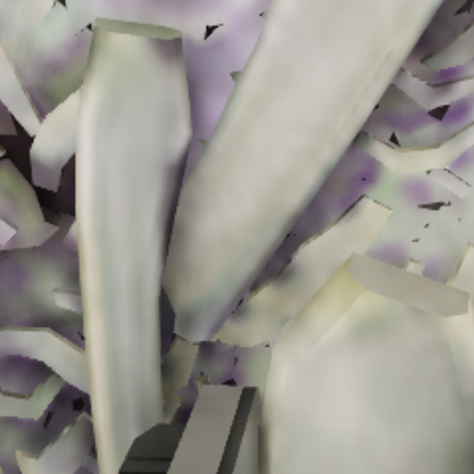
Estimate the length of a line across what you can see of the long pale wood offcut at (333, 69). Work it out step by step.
True span ≈ 1.7 cm
Opposite edges: (263, 25), (380, 99)
Apparent span = √((380 - 263)² + (99 - 25)²) = 138 px
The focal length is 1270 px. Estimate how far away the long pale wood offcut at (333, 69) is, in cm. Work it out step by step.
Depth = focal length × true span / apparent span = 1270 × 1.7 / 138 = 15.6 cm
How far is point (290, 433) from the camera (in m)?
0.15
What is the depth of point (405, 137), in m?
0.17
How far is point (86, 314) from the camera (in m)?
0.17
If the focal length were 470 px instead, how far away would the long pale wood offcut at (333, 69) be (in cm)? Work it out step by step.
Depth = focal length × true span / apparent span = 470 × 1.7 / 138 = 5.8 cm
